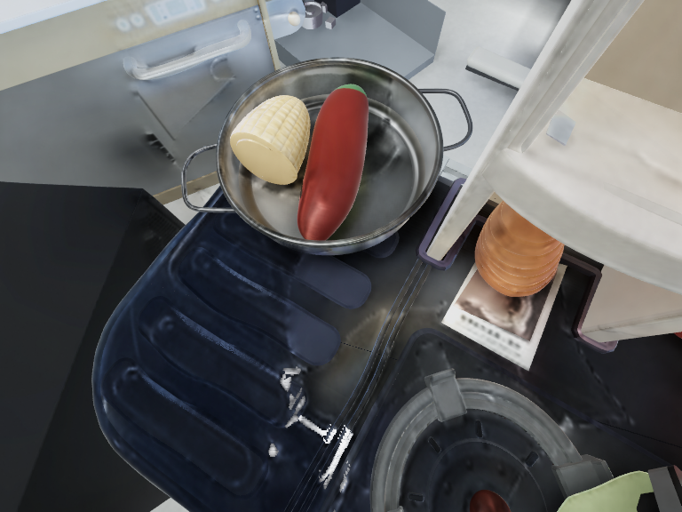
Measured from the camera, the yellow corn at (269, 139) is 13.7 cm away.
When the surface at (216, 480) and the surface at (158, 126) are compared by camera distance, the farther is the surface at (158, 126).
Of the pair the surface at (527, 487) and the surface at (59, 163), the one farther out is the surface at (59, 163).
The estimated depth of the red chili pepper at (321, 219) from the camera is 13.9 cm.
